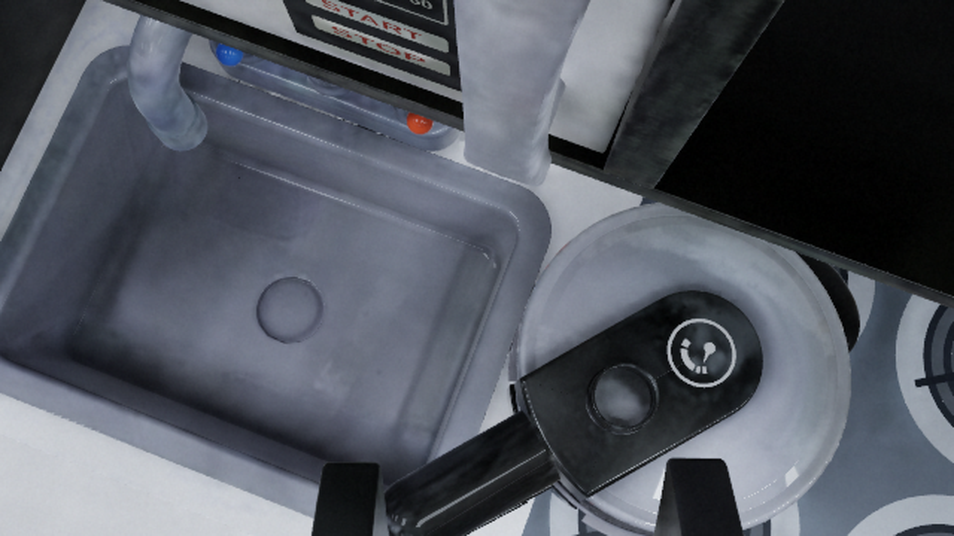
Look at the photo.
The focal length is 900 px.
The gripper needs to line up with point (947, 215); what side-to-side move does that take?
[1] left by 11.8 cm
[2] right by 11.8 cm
[2] right by 11.8 cm
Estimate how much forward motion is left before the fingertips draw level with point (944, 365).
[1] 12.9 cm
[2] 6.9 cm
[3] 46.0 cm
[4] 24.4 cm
[4] 24.4 cm
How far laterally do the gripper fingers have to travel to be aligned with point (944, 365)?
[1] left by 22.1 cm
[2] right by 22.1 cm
[2] right by 22.1 cm
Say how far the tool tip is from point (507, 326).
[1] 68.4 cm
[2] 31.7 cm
[2] 31.7 cm
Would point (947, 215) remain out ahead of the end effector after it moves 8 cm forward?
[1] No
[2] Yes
[2] Yes
